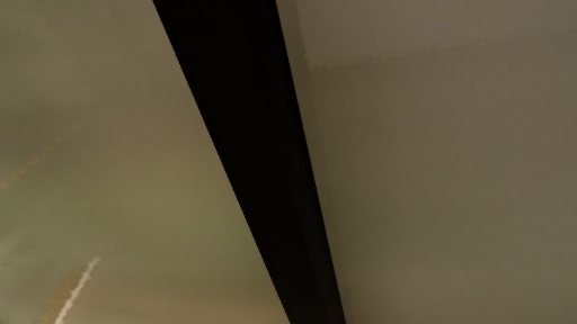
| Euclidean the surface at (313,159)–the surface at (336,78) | 5.4 centimetres |
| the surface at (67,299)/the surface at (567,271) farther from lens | the surface at (67,299) |
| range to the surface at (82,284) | 37.0 centimetres |
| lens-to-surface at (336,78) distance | 15.2 centimetres |
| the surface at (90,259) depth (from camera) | 32.6 centimetres |
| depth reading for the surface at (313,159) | 18.6 centimetres |
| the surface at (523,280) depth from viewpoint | 21.4 centimetres |
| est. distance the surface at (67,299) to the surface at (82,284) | 7.8 centimetres |
